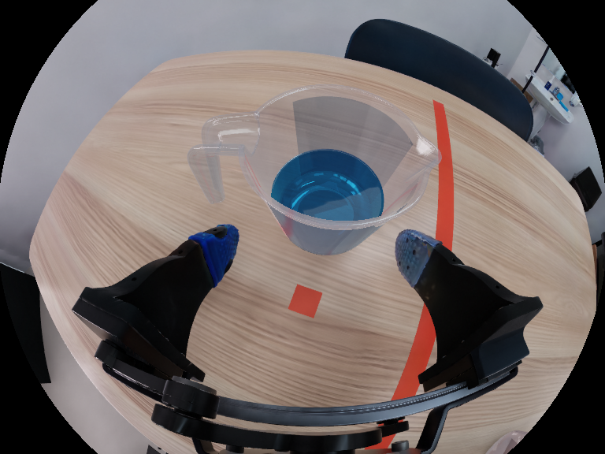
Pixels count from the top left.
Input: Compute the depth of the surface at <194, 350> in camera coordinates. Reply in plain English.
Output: I'd say 130 millimeters.
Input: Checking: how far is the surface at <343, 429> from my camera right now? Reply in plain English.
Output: 105 millimeters.
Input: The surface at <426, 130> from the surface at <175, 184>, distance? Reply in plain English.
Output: Straight line: 301 millimeters.
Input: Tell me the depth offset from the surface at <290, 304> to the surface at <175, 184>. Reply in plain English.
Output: The surface at <175, 184> sits 44 millimeters further back.
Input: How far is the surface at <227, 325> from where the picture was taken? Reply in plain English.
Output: 139 millimeters from the camera.
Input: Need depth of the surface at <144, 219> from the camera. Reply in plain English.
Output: Looks like 175 millimeters.
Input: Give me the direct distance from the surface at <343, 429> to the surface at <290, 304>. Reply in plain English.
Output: Roughly 112 millimeters.
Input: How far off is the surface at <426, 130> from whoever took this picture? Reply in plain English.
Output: Maybe 215 millimeters.
